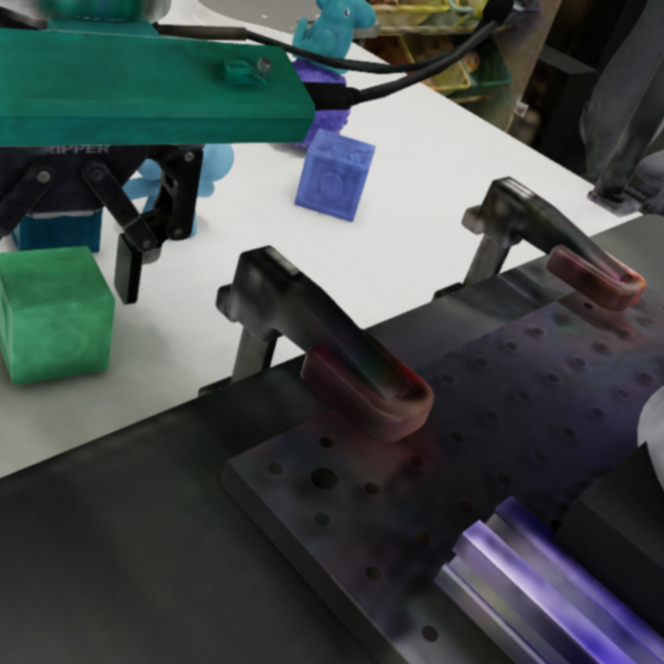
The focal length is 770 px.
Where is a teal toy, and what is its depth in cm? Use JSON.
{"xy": [315, 40], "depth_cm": 69.5}
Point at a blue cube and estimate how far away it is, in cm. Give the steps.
Pixel: (340, 182)
Edges: (321, 213), (345, 136)
Size in pixels = sqrt((345 - 321)^2 + (213 - 136)^2) = 81 px
Actual size ≈ 7.3 cm
Distance = focal length * actual size / size in pixels = 770 * 7.3 / 81 = 69.4 cm
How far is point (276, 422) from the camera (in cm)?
31.0
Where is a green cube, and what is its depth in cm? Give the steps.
Pixel: (48, 316)
Edges: (48, 248), (59, 377)
Size in pixels = sqrt((59 - 48)^2 + (377 - 248)^2) = 129 px
Actual size ≈ 7.5 cm
Distance = focal length * actual size / size in pixels = 770 * 7.5 / 129 = 44.8 cm
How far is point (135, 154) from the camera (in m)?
0.387
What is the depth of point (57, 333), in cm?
41.8
